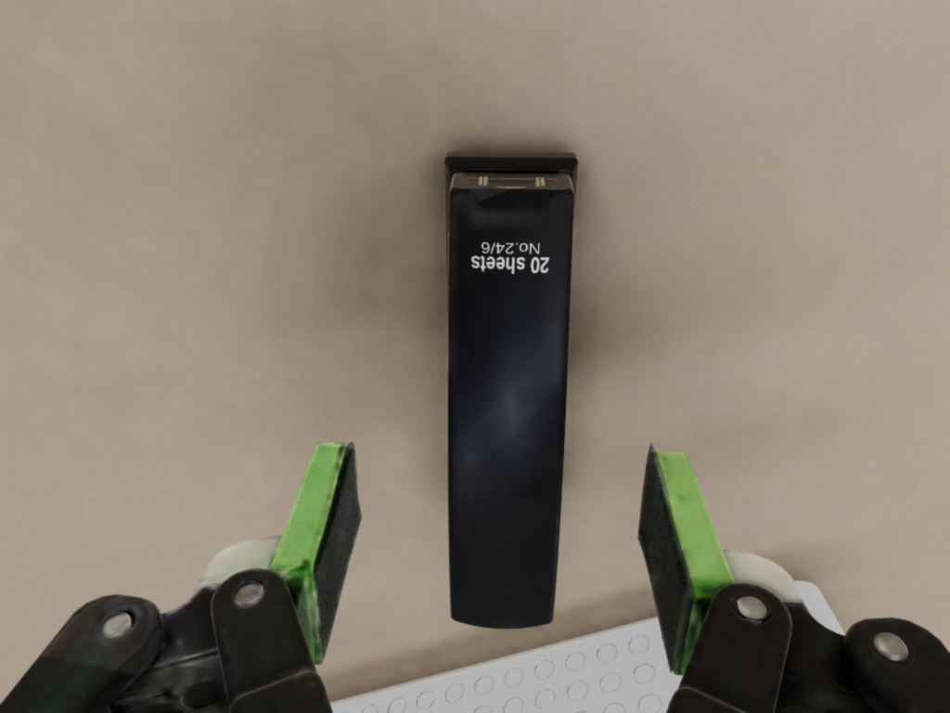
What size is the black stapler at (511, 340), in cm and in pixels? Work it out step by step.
True size ≈ 12.1 cm
Opposite edges: (511, 152), (511, 629)
Apparent size = 629 − 152 = 477 px
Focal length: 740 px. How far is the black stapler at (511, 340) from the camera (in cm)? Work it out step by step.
Distance from the camera = focal length × true size / apparent size = 740 × 12.1 / 477 = 18.8 cm
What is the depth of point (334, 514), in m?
0.14
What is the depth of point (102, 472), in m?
0.25
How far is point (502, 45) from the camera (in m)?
0.18
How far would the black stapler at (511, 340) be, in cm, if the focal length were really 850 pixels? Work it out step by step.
Distance from the camera = focal length × true size / apparent size = 850 × 12.1 / 477 = 21.6 cm
